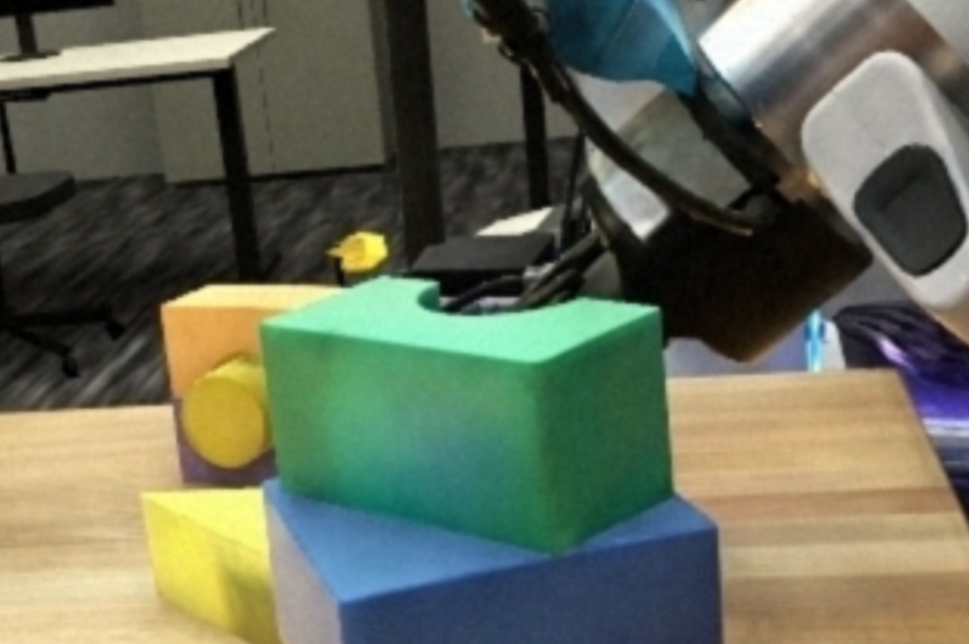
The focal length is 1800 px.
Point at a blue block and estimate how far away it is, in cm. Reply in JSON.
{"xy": [428, 611], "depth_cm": 32.7}
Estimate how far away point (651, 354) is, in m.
0.34
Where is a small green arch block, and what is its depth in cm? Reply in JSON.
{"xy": [453, 394], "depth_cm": 33.5}
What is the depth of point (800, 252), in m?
0.48
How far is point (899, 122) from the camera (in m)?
0.45
